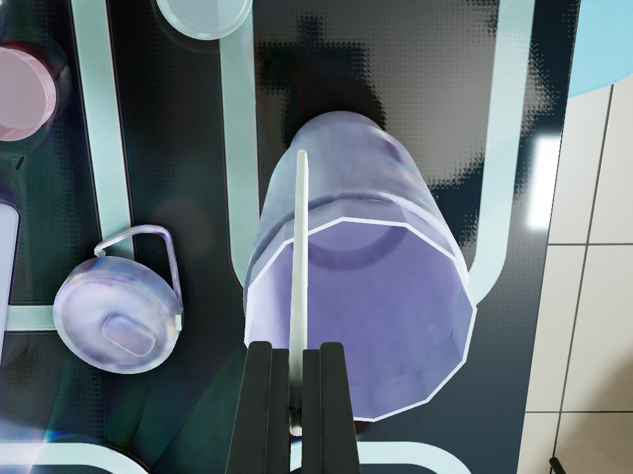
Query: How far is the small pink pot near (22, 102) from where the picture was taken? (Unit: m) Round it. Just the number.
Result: 0.44
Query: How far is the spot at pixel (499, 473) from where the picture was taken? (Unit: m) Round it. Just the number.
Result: 0.56
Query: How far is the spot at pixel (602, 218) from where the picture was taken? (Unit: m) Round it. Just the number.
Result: 1.29
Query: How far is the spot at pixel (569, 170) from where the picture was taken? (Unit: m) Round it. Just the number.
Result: 1.25
